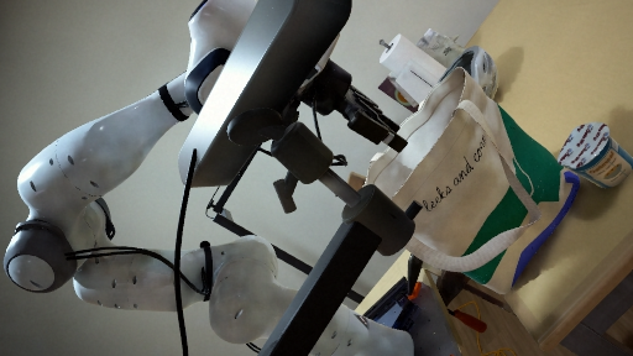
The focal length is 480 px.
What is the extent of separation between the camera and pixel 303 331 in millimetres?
287

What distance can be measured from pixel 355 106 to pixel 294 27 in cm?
47.3

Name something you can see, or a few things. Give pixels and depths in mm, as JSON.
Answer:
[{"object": "paper towel roll", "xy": [398, 63], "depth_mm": 1648}, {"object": "dark maroon packet", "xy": [392, 90], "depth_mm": 1910}, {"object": "cup", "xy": [612, 166], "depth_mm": 814}]

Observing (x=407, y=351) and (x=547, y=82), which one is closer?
(x=407, y=351)

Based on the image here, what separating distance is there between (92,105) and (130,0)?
468 mm

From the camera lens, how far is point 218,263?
0.87 meters

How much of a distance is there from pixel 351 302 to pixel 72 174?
1869mm

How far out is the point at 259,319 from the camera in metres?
0.76

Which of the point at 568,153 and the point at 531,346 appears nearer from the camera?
the point at 568,153

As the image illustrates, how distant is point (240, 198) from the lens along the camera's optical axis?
217.5cm

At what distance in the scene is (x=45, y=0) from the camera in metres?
1.86

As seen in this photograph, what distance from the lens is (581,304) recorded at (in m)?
0.77

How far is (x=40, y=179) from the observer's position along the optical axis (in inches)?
28.20

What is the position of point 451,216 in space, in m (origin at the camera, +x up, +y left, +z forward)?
(-0.067, -0.234, 0.825)

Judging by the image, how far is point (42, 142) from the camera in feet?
6.77

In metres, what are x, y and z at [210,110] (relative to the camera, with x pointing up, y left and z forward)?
(0.040, 0.063, 0.285)

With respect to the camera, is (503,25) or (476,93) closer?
(476,93)

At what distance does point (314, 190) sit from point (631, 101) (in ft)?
4.62
